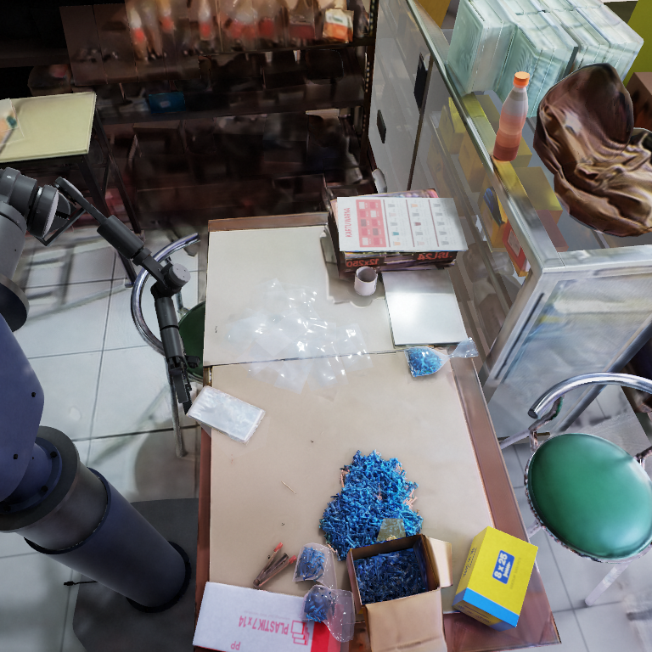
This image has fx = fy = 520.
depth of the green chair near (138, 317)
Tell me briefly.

The depth is 1.459 metres.

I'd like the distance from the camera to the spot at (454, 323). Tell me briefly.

I'd estimate 1.382 metres.

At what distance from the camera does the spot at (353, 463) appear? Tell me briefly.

Roughly 1.156 metres from the viewpoint.

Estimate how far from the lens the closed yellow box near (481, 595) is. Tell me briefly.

0.925 metres, roughly.

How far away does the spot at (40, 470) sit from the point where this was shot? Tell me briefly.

Maybe 0.877 metres.

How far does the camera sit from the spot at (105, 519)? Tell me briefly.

Depth: 1.059 metres.

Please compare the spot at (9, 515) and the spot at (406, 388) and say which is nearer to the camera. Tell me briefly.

I'd say the spot at (9, 515).

